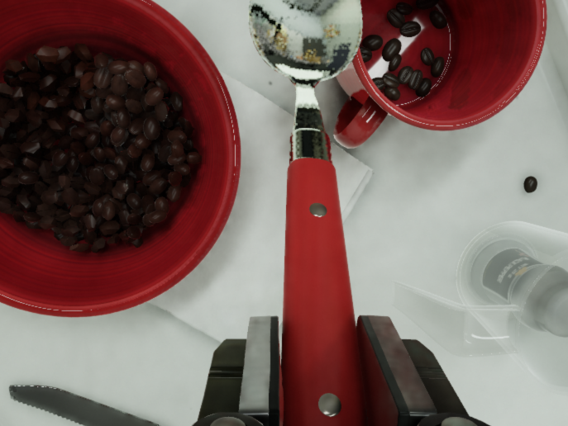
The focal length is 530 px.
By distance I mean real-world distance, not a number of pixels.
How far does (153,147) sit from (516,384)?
0.964ft

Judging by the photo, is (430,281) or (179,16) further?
(430,281)

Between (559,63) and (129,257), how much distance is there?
278 millimetres

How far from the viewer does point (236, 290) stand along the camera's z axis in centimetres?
32.8

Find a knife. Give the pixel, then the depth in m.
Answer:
(84, 416), 0.336 m

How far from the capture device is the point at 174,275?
26.5 centimetres

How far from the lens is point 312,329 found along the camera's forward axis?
112mm

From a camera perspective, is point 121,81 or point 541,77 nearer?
point 121,81

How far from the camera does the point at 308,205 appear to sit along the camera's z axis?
0.442ft

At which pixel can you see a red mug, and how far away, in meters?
(498, 34), 0.271 meters

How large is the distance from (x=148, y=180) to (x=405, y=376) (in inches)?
9.13

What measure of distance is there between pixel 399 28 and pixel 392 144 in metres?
0.068

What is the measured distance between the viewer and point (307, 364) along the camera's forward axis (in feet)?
0.352

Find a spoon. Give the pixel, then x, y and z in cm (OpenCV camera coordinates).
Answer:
(325, 395), at (0.8, 3.6, 10.3)

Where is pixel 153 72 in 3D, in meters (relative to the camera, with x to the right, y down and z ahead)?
(-0.069, -0.075, 0.279)

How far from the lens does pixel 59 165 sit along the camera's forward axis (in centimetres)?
28.4

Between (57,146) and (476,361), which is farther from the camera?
(476,361)

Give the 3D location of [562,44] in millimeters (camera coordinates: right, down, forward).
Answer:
(162, -98, 309)

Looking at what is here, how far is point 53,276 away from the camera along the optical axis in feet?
0.914

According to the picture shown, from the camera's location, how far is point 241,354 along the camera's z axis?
0.344 ft
